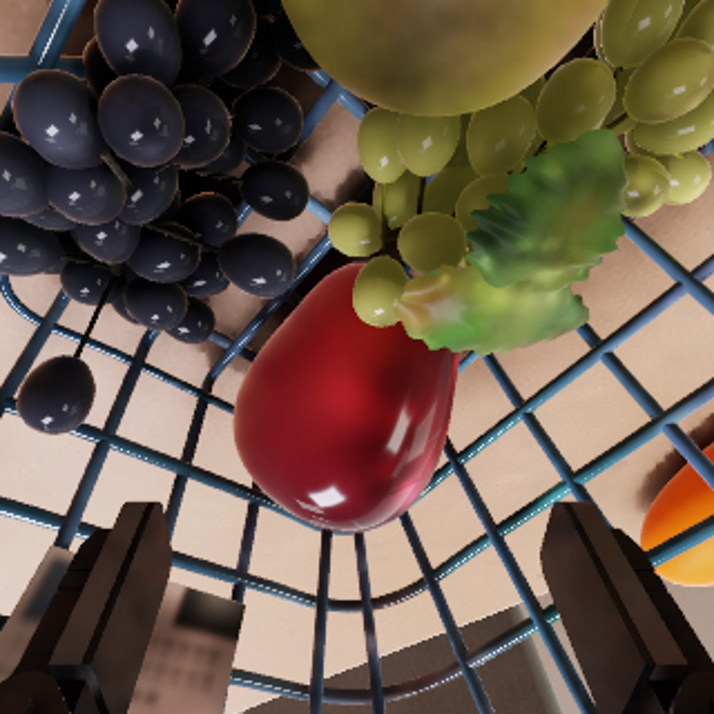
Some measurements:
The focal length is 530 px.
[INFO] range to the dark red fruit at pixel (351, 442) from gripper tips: 3 centimeters
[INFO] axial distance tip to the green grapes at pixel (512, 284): 3 centimeters
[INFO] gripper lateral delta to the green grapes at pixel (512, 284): Right: 4 centimeters
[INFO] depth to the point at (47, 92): 9 centimeters
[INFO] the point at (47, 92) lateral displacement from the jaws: Left: 6 centimeters
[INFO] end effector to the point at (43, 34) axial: 2 centimeters
